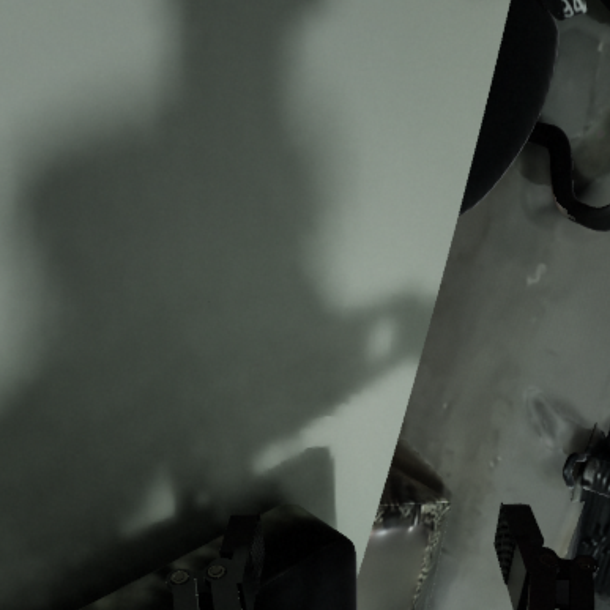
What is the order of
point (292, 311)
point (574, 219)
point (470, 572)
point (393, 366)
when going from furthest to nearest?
1. point (470, 572)
2. point (574, 219)
3. point (393, 366)
4. point (292, 311)

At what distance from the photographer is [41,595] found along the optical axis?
0.496 feet

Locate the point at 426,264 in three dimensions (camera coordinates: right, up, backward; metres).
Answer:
(0.048, 0.017, -0.232)

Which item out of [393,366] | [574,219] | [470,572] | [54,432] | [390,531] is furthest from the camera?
[470,572]

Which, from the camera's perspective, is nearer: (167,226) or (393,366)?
(167,226)

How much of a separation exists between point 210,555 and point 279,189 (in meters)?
0.116

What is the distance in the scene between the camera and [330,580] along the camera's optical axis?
0.560ft

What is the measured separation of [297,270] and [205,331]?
0.037 metres

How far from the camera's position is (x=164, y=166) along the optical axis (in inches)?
6.16

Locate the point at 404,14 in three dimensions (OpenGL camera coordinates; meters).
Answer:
(0.034, 0.108, -0.198)

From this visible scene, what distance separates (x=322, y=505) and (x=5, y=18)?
0.645ft

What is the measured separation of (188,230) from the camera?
0.165m

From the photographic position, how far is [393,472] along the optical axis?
97.0cm

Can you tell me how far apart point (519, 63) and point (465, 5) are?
655mm

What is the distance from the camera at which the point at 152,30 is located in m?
0.145

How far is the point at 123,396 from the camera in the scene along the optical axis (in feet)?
0.528

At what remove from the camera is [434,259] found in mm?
234

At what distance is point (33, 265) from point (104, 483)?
0.218 ft

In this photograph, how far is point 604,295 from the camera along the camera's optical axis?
2.594 ft

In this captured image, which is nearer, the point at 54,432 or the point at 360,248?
the point at 54,432

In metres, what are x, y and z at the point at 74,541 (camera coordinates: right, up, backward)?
(-0.070, -0.068, -0.157)

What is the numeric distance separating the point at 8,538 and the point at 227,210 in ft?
0.373
